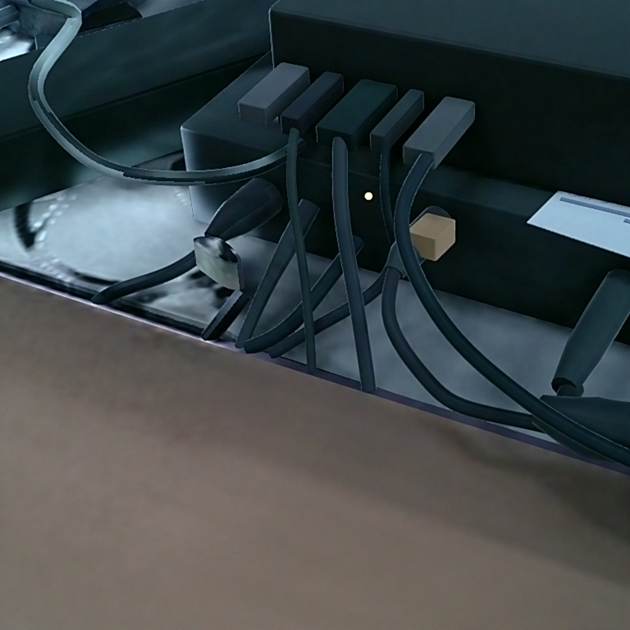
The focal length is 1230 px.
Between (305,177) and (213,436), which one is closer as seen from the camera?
(213,436)

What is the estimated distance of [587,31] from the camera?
437mm

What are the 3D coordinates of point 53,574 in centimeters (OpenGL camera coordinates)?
(-8.4, -8.4, -39.7)

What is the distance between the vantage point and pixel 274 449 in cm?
43.1

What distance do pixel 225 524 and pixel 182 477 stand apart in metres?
0.027

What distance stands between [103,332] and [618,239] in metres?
0.198

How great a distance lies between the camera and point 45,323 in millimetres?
487

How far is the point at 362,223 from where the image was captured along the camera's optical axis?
484mm

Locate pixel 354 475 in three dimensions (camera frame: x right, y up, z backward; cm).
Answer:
(1.4, -5.5, -41.9)

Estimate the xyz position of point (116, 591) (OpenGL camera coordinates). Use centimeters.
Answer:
(-6.3, -8.8, -39.0)

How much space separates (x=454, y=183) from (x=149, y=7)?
31.0 centimetres

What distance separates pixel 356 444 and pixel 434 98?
0.427ft

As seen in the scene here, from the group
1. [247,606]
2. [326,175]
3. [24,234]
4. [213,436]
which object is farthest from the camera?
[24,234]

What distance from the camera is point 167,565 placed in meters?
0.397

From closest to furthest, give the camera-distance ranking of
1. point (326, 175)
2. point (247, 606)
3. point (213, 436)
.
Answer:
point (247, 606), point (213, 436), point (326, 175)

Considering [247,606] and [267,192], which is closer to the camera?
[247,606]

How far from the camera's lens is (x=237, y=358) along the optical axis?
0.461 m

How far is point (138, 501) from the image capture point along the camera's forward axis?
0.419m

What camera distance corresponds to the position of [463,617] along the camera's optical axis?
14.76 inches

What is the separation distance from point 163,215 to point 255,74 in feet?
0.240

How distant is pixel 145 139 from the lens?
22.23 inches

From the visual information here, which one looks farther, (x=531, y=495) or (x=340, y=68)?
(x=340, y=68)

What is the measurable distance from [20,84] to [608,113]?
10.93 inches
